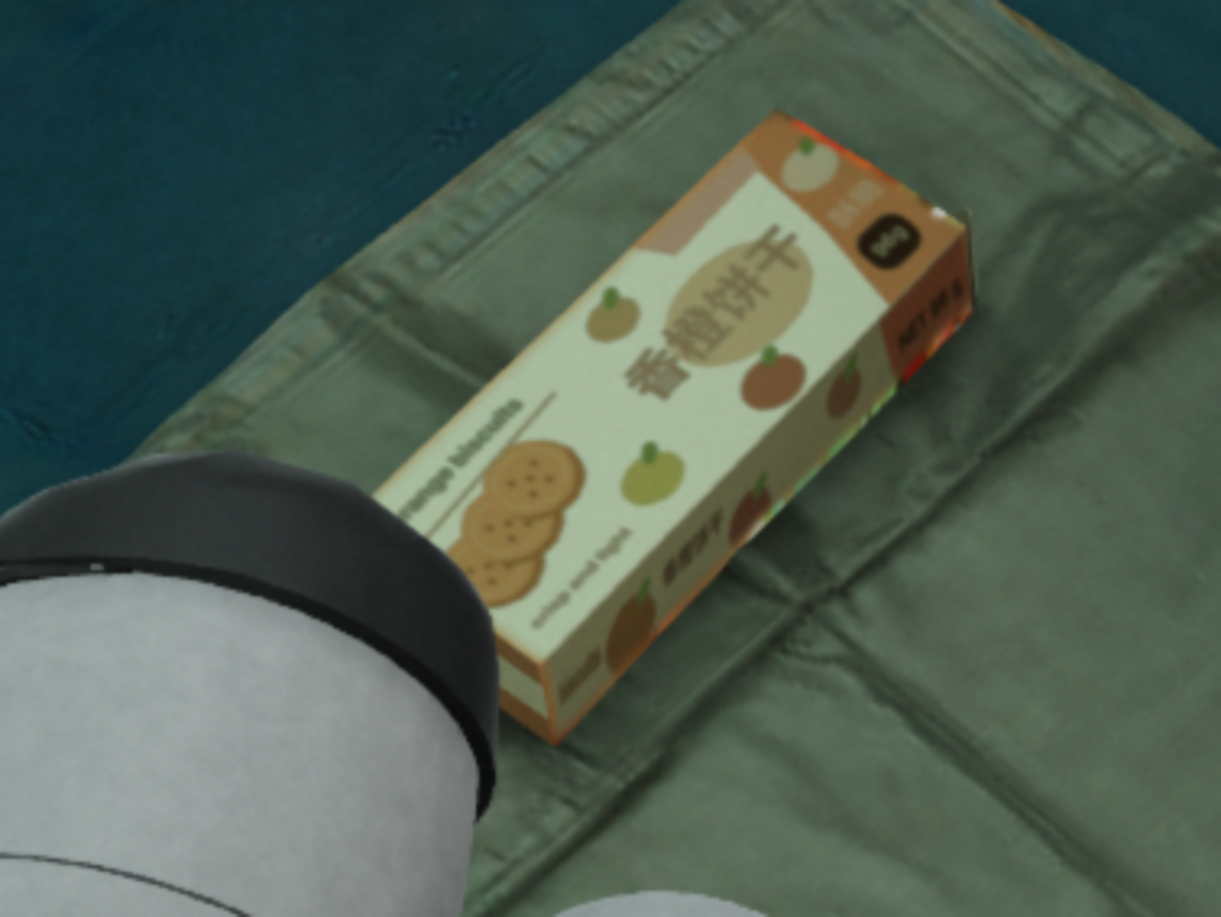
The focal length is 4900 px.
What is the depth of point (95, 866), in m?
0.85
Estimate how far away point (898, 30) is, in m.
1.79
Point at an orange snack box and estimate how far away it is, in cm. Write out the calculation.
Pixel: (736, 293)
Edges: (576, 298), (783, 505)
Apparent size = sqrt((783 - 576)^2 + (505 - 298)^2) = 293 px
True size ≈ 9.9 cm
Distance from the camera = focal length * true size / apparent size = 4900 * 9.9 / 293 = 165.6 cm
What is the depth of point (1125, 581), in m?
1.64
